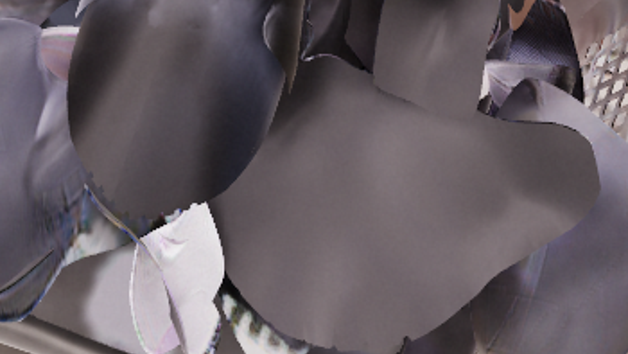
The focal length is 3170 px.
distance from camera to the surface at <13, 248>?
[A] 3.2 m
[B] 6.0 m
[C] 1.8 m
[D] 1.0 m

C

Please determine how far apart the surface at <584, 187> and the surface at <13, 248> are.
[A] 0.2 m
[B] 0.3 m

B

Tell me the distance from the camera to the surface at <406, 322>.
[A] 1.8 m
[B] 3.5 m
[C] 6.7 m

A

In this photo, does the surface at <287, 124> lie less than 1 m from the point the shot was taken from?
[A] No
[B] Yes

A

